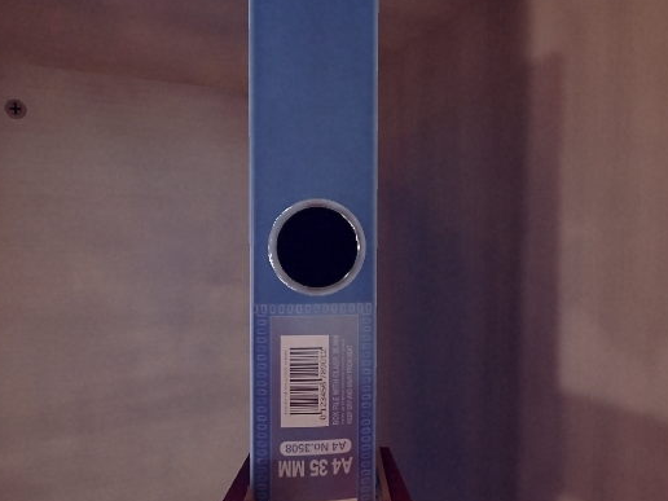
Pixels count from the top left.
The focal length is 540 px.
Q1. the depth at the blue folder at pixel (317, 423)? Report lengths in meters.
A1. around 0.16 m

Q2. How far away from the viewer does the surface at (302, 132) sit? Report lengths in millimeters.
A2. around 157 mm

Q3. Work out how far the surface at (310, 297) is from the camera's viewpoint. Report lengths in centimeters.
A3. around 16 cm

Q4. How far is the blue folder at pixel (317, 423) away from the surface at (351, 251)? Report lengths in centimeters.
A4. around 5 cm

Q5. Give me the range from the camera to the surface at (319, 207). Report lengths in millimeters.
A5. around 157 mm

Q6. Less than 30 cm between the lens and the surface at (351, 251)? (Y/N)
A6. Y

